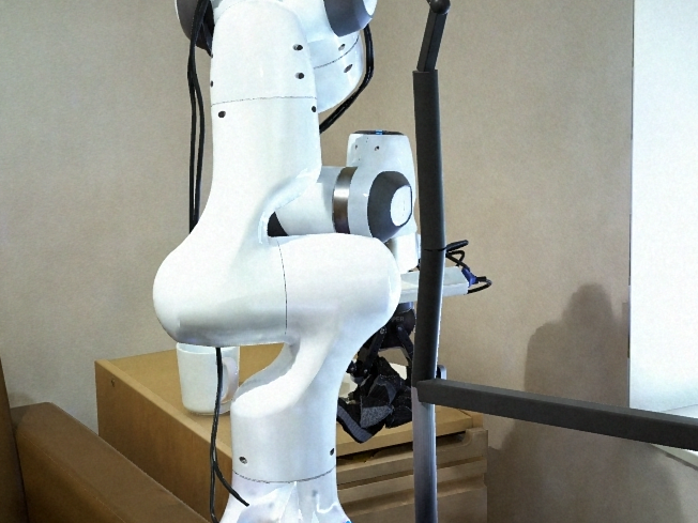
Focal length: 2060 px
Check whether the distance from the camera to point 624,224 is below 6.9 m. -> Yes.
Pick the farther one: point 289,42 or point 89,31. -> Point 89,31.
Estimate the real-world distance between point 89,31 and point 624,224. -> Approx. 1.04 m.
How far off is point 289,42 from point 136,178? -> Approx. 1.40 m.
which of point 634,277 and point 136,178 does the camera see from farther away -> Point 136,178.
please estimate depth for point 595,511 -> Approx. 2.93 m.
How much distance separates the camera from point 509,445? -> Approx. 3.12 m.
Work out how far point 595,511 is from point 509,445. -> Approx. 0.23 m.
